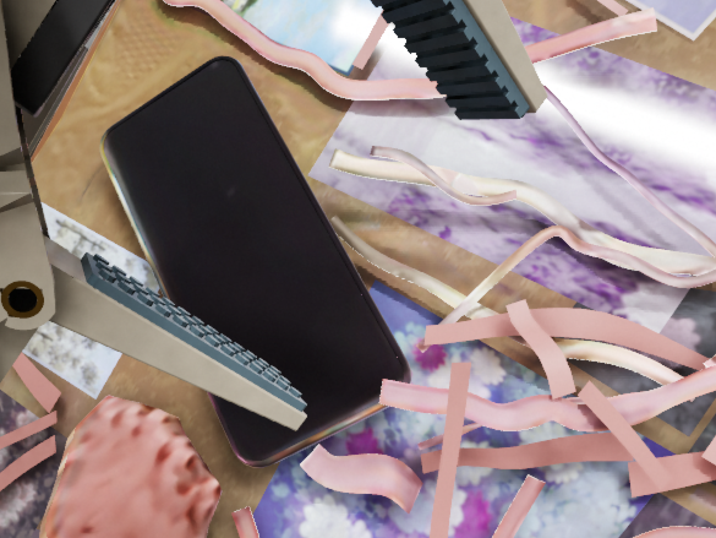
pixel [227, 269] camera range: 0.221 m.
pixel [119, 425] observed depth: 0.208 m.
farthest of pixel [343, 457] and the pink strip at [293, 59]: The pink strip at [293, 59].
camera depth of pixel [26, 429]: 0.222 m.
